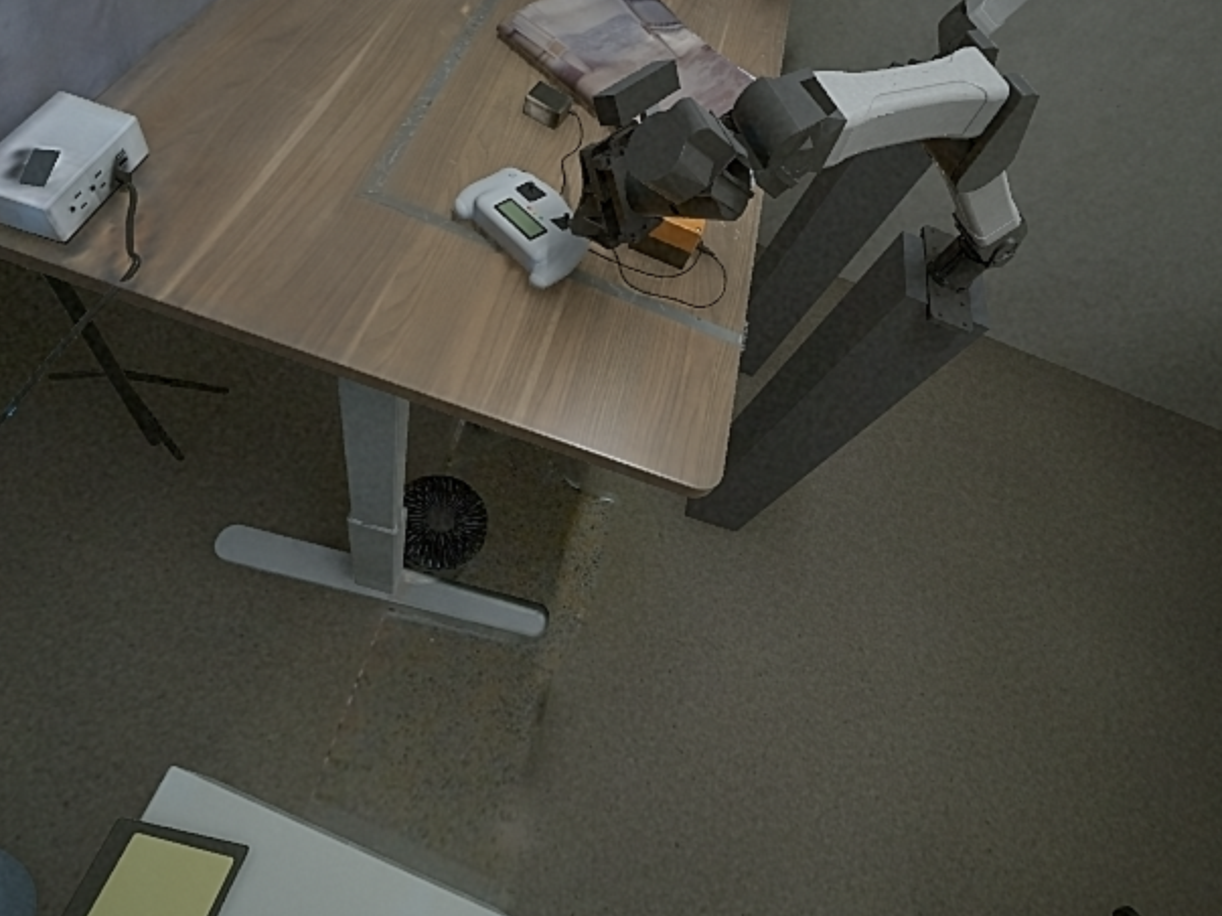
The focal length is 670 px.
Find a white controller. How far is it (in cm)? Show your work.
Pixel: (511, 201)
Endpoints: (480, 180), (574, 267)
Apparent size = sqrt((574 - 480)**2 + (267 - 180)**2) = 128 px
Actual size ~ 14.8 cm
Distance = focal length * actual size / apparent size = 670 * 14.8 / 128 = 77.5 cm
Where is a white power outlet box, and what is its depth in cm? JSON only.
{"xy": [17, 173], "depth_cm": 58.6}
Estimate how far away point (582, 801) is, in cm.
129.7
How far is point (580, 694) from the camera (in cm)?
139.2
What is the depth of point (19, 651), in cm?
115.1
